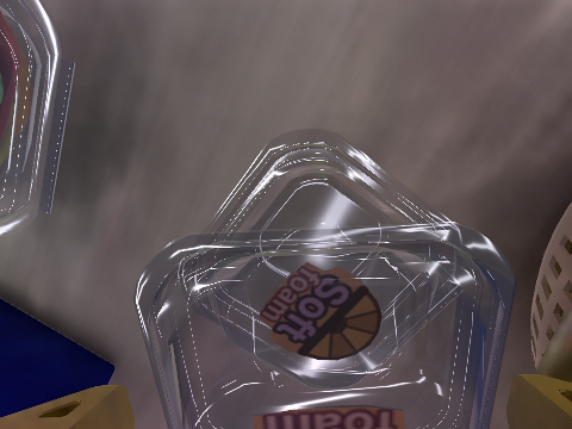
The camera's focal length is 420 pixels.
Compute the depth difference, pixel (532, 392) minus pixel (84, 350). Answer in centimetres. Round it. Approx. -11 cm
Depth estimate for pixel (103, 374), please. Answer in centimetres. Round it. Approx. 18 cm
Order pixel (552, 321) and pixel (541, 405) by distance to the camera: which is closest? Pixel (541, 405)
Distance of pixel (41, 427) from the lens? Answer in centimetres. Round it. Approx. 8 cm
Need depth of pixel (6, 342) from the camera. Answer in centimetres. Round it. Approx. 17 cm
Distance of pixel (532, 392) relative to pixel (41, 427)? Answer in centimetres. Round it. Approx. 9 cm
